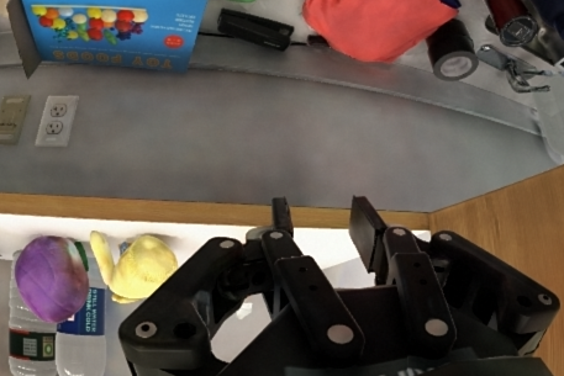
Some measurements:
What is the distance that the fingertips are from the yellow plush toy at (146, 276)? [centimetres] -> Approx. 15.7 cm.
What's the fingertip-to-target distance if the target is the point at (188, 24)? [centimetres] -> Approx. 43.7 cm.
In the approach direction, what's the distance between the fingertips and the point at (99, 301)? [centimetres] -> Approx. 16.2 cm.
